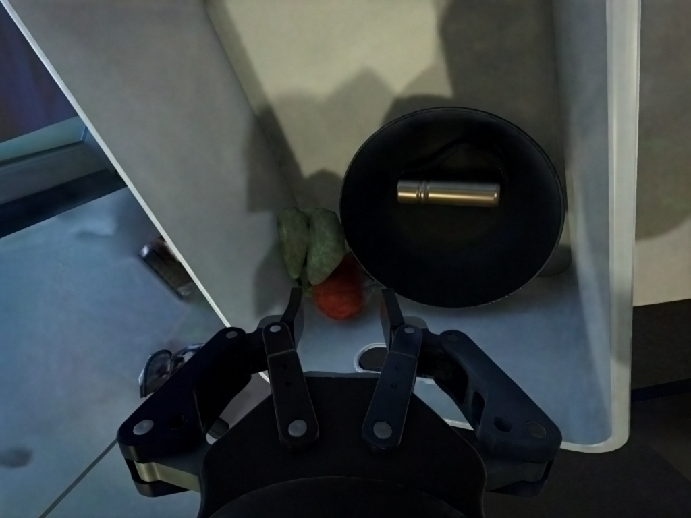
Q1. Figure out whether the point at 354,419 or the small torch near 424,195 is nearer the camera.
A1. The point at 354,419 is closer to the camera.

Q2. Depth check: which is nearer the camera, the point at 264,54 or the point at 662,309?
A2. Looks like the point at 264,54.

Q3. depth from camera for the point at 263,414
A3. Approximately 104mm.

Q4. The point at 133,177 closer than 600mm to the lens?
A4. Yes.

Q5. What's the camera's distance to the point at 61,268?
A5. I'd estimate 1475mm.

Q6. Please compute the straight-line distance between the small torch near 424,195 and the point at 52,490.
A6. Roughly 1816mm.

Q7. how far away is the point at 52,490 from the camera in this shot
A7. 1222mm.

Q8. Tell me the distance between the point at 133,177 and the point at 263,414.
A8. My estimate is 226mm.

